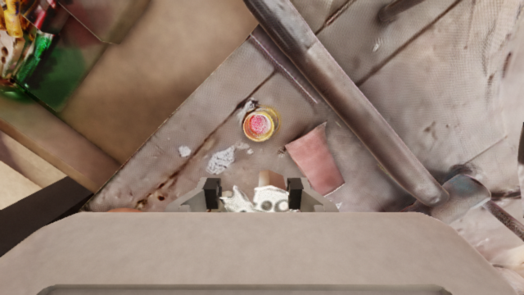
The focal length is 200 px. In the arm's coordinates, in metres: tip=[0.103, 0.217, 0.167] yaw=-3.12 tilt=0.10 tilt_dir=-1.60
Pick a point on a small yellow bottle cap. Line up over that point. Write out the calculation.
Small yellow bottle cap: at (261, 128)
Going straight down, the gripper lands at: (256, 148)
Offset right in the image ≈ 0.006 m
Offset up in the image ≈ 0.026 m
Image right, in the arm's axes = (cos(yaw), sin(yaw)) = (cos(-3.12), sin(-3.12)) = (-1.000, -0.022)
Image up, in the arm's axes = (-sin(yaw), cos(yaw)) = (0.022, -1.000)
Move = offset right × image right + offset up × image up = 0.006 × (-1.000, -0.022) + 0.026 × (0.022, -1.000) = (-0.005, -0.026) m
Goal = tip + move = (0.103, 0.217) + (-0.005, -0.026) = (0.098, 0.191) m
Length of the move = √((-0.005)² + (-0.026)²) = 0.026 m
Already lined up (within 0.02 m)? 0.026 ≥ 0.02, so no
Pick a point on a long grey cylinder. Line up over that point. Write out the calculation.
Long grey cylinder: at (343, 95)
Going straight down, the gripper lands at: (256, 148)
Offset right in the image ≈ 0.083 m
Offset up in the image ≈ 0.063 m
Image right, in the arm's axes = (cos(yaw), sin(yaw)) = (cos(-3.12), sin(-3.12)) = (-1.000, -0.022)
Image up, in the arm's axes = (-sin(yaw), cos(yaw)) = (0.022, -1.000)
Move = offset right × image right + offset up × image up = 0.083 × (-1.000, -0.022) + 0.063 × (0.022, -1.000) = (-0.082, -0.065) m
Goal = tip + move = (0.103, 0.217) + (-0.082, -0.065) = (0.021, 0.152) m
Length of the move = √((-0.082)² + (-0.065)²) = 0.105 m
Already lined up (within 0.02 m)? 0.105 ≥ 0.02, so no
